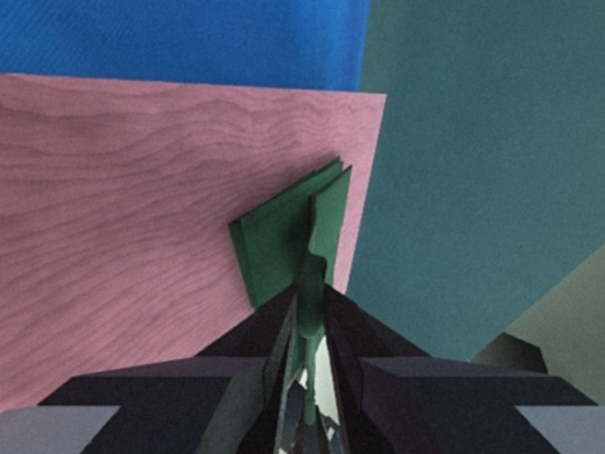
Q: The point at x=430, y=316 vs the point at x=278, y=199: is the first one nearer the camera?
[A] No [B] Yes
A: [A]
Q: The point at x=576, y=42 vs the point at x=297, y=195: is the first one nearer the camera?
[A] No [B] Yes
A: [A]
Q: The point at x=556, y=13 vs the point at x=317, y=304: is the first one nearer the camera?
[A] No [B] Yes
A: [A]
